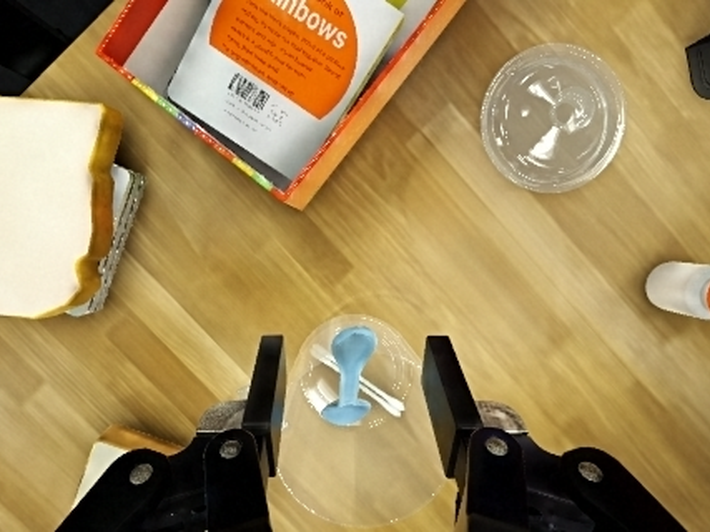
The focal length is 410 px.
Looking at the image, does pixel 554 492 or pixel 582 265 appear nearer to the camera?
pixel 554 492

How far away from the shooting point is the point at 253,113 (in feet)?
0.722

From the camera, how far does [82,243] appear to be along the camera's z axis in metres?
0.234

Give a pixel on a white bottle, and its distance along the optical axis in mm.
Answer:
[689,288], 258 mm

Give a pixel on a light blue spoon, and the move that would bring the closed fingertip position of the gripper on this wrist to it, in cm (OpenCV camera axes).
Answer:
(350, 364), offset (-0.2, 1.7, 5.2)

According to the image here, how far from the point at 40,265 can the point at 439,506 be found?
31.2cm

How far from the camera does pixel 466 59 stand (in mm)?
274

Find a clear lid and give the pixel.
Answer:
[567,142]

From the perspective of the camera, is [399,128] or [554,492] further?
[399,128]

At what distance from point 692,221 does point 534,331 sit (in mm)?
129

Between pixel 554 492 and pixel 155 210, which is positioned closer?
pixel 554 492

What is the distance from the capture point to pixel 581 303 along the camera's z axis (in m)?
0.293

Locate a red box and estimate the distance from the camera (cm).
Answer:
[153, 29], 19.3 cm

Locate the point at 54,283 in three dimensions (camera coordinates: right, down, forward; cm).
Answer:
(-18.0, 1.0, 23.6)

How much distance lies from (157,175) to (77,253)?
0.235ft

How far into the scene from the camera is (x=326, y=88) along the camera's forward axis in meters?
0.216

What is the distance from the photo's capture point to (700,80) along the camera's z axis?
281 millimetres

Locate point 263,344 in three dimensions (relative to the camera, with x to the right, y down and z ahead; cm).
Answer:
(-2.9, 2.5, 12.8)

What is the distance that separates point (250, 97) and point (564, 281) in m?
0.236

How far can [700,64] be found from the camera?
0.280 m

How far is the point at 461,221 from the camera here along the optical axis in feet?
0.931
